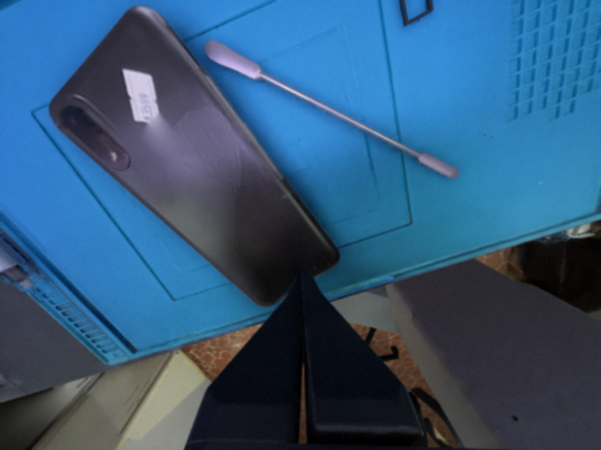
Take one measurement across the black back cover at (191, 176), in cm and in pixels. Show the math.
Real size ~ 7.4 cm
Edge pixels: (155, 214), (245, 123)
Apparent size = sqrt((245 - 155)**2 + (214 - 123)**2) = 128 px
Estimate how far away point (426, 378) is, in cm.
31.5
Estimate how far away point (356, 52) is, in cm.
9.6
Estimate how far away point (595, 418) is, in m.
0.156
